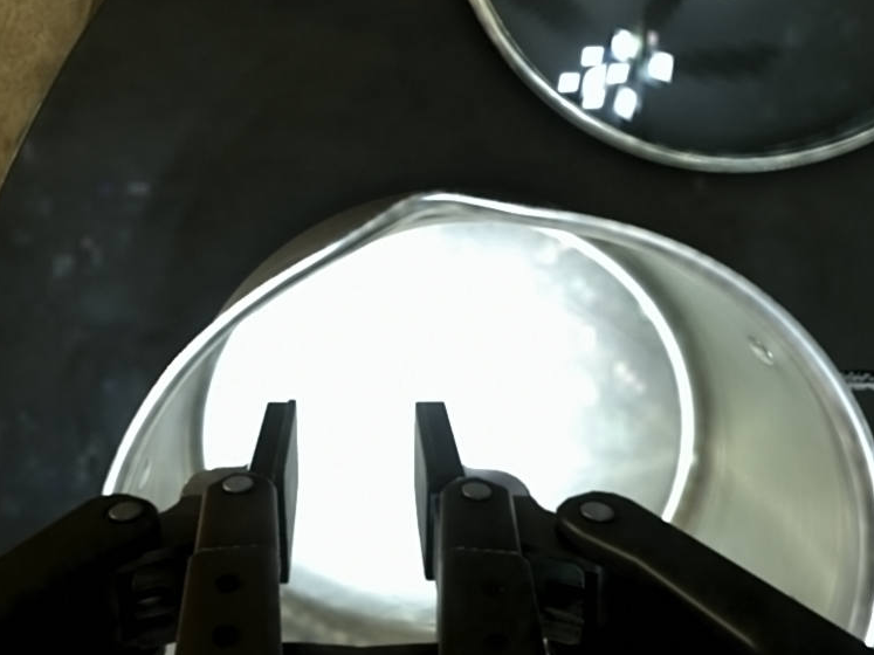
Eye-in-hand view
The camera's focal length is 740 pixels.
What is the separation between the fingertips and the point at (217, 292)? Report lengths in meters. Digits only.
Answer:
0.171
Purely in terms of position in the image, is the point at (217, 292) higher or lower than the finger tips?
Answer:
higher
